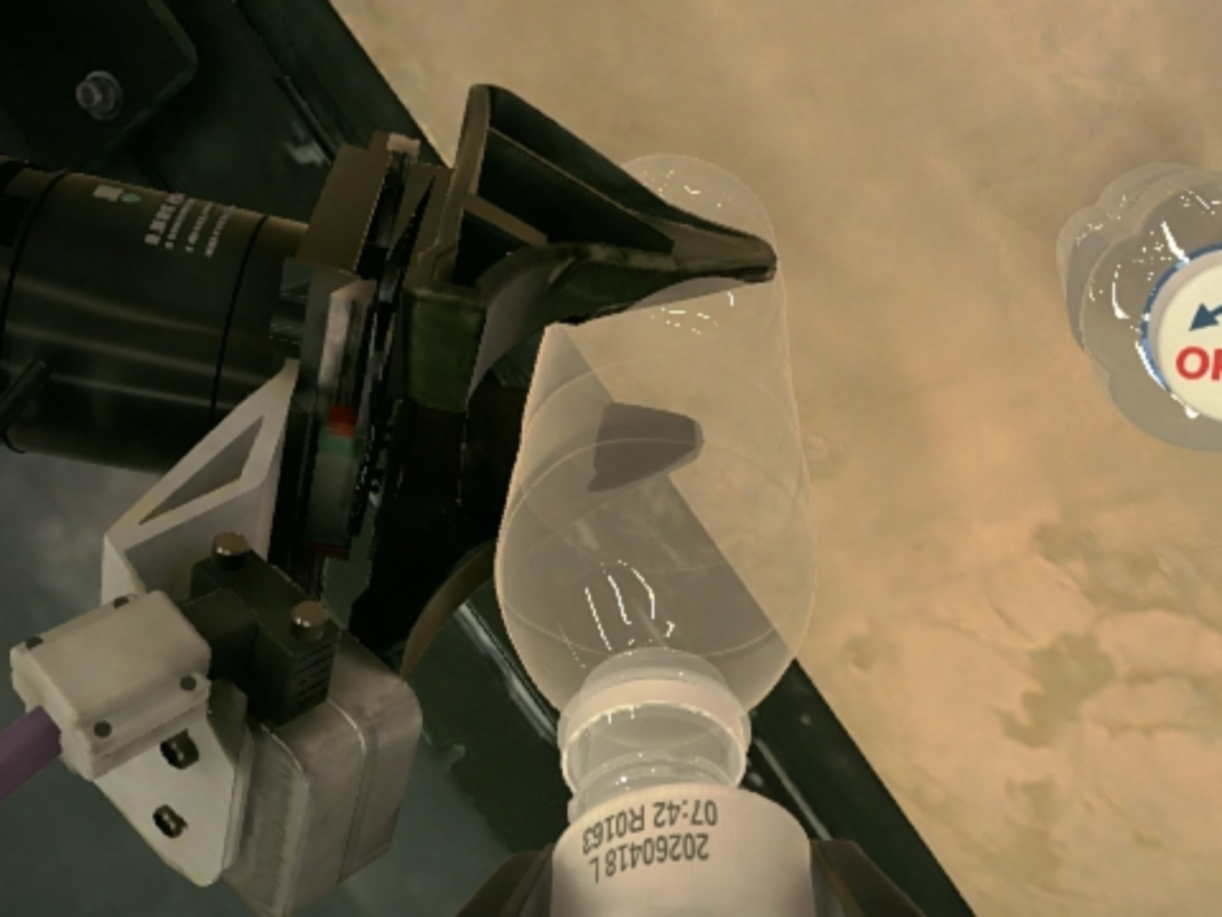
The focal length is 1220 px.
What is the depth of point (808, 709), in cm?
46.9
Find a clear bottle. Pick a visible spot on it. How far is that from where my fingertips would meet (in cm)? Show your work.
Where the fingertips would meet: pixel (684, 830), depth ≈ 14.2 cm
Clear bottle: pixel (673, 426), depth ≈ 22.9 cm
Forward = object depth − fingertip depth = 22.9 − 14.2 = 8.7 cm
Right of the fingertips ≈ -0.8 cm
Down from the fingertips ≈ -4.9 cm
Distance = √(forward² + right² + down²) = √(8.7² + (-0.8)² + (-4.9)²) = 10.0 cm
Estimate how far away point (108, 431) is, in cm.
23.1
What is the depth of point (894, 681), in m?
0.443
